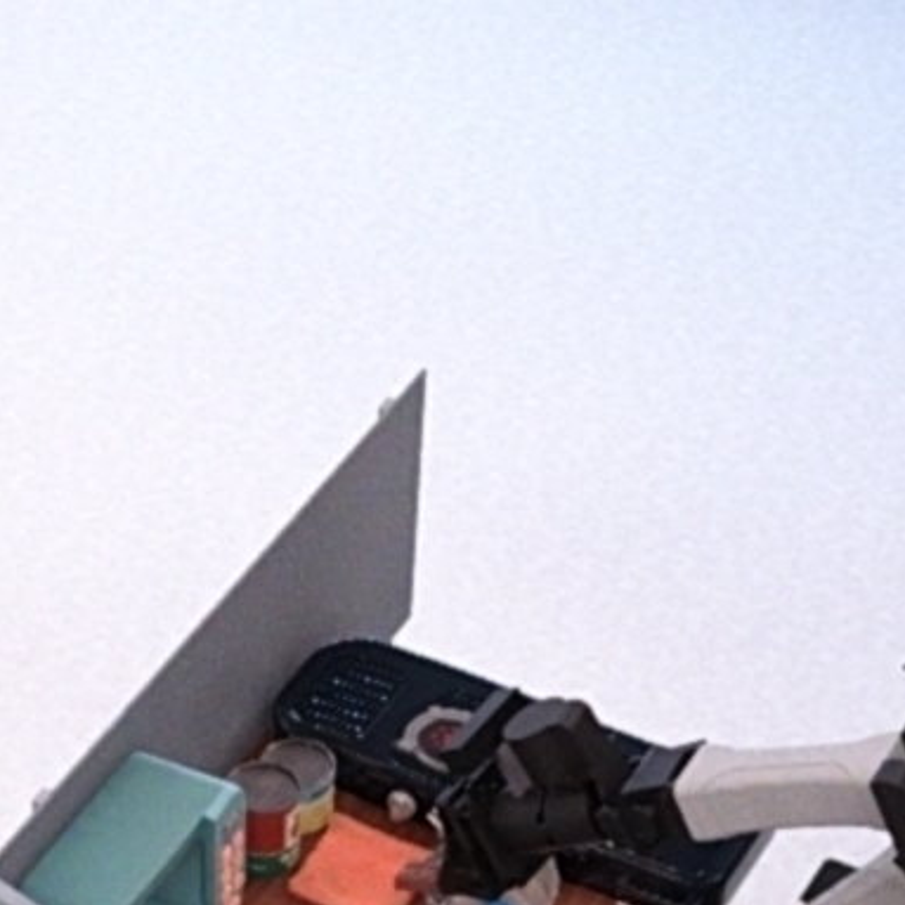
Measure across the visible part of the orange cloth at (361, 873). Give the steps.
True size: about 10.2 cm
Edge pixels: (312, 850), (413, 898)
Apparent size = sqrt((413 - 312)^2 + (898 - 850)^2) = 112 px
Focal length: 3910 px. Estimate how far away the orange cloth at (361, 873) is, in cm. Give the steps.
Depth = focal length * true size / apparent size = 3910 * 10.2 / 112 = 356.1 cm
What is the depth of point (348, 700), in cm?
352.0
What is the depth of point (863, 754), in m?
2.95
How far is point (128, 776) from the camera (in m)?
3.28
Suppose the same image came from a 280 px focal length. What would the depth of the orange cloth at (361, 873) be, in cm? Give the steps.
Depth = focal length * true size / apparent size = 280 * 10.2 / 112 = 25.5 cm
